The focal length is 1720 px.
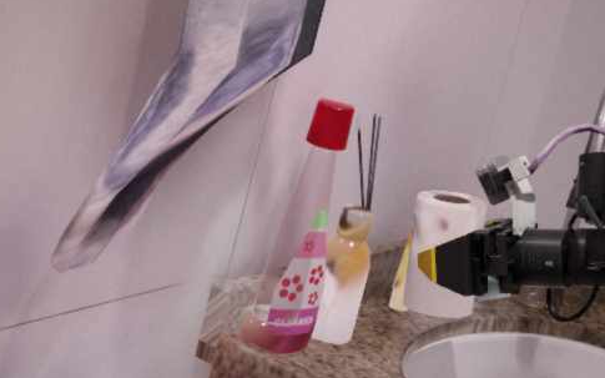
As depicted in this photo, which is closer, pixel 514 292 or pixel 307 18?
pixel 307 18

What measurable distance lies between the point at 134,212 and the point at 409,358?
0.462 m

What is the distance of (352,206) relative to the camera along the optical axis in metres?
1.686

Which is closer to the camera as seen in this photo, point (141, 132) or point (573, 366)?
point (141, 132)

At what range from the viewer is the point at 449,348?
1.860 metres

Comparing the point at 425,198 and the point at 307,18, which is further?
the point at 425,198

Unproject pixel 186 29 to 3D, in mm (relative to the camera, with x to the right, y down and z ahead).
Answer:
(-92, -126, 1359)

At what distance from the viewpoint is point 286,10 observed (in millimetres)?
1409

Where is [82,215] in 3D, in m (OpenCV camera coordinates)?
(-0.173, 0.021, 1.353)

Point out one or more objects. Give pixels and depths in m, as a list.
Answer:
- hanging towel (235, 63): 1.379 m
- pink cleaner bottle (304, 235): 1.591 m
- reed diffuser bottle (338, 312): 1.684 m

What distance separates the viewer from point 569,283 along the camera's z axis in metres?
1.666

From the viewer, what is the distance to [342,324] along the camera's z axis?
5.543 feet

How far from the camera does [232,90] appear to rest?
4.605 feet

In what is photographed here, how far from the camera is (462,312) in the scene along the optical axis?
5.589ft

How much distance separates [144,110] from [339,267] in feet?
1.171

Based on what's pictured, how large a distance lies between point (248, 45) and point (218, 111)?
60mm

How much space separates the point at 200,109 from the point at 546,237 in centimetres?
42.7

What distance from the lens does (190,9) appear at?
135.5 cm
